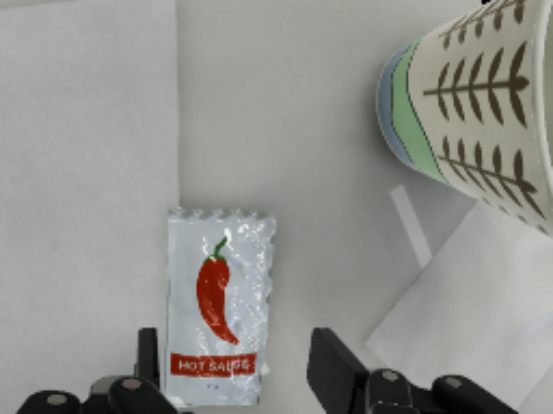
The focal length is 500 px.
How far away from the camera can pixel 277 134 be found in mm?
201

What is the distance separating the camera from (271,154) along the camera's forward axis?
202 mm

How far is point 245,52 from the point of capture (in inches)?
7.60

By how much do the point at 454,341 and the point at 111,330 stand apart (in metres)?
0.169

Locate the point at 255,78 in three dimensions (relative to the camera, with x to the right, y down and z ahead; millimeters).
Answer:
(-6, -51, 196)

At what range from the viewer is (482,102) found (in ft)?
0.413

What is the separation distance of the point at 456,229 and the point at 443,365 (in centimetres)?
7.0

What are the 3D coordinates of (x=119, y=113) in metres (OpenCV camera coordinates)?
(-0.058, -0.037, 0.182)

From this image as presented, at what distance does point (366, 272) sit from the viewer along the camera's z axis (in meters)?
0.220

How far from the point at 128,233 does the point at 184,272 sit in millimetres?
27

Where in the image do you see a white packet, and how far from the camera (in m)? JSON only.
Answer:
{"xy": [219, 294], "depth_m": 0.197}

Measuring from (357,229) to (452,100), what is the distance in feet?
0.284

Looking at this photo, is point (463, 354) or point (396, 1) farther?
point (463, 354)

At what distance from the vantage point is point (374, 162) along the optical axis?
0.214 metres

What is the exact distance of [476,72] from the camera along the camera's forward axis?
128 millimetres

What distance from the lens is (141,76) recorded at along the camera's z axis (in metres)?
0.182
